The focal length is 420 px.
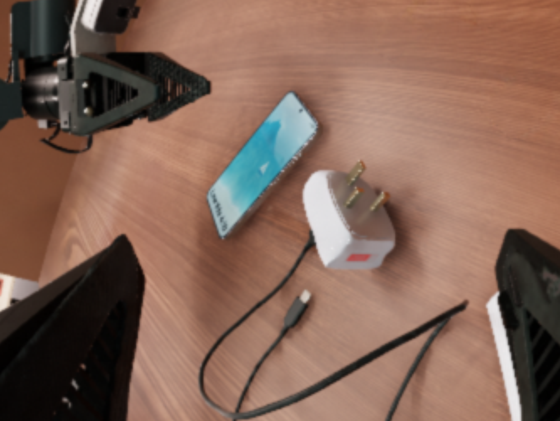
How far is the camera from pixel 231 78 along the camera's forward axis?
486 mm

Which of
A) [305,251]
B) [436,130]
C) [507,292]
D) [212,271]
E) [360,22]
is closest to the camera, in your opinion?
[507,292]

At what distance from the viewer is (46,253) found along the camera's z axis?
3.064ft

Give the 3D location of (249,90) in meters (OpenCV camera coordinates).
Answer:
(-0.034, -0.133, 0.450)

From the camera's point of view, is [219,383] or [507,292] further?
[219,383]

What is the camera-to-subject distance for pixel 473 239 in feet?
0.773

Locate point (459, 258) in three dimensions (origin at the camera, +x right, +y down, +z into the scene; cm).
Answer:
(11.0, 3.0, 23.9)

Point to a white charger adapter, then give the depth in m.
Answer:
(350, 202), 0.255 m

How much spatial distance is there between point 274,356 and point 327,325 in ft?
0.191

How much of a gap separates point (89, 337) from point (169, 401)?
396mm

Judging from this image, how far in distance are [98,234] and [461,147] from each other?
608 mm

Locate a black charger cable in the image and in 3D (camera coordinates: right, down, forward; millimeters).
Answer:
(281, 403), at (0, 78, 158)

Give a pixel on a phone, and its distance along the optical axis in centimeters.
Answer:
(283, 123), 37.9 centimeters

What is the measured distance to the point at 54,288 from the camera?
6.9 cm

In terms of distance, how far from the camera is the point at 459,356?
8.74 inches

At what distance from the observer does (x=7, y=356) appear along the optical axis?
52 millimetres

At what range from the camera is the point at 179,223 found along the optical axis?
0.482 metres

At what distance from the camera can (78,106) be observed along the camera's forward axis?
30.0 centimetres

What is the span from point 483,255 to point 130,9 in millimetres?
342

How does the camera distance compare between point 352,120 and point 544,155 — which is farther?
point 352,120
